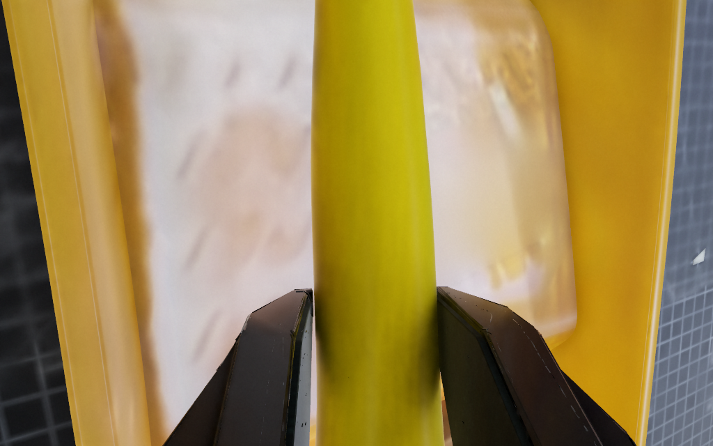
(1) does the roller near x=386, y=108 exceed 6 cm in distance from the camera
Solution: yes
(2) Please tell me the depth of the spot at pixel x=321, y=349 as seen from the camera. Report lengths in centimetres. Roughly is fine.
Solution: 9
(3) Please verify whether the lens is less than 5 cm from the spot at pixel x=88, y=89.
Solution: no
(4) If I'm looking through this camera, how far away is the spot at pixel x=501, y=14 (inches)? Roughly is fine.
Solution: 6
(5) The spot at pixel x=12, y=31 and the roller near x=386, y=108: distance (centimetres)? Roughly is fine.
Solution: 5
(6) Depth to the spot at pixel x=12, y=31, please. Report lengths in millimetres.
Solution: 72
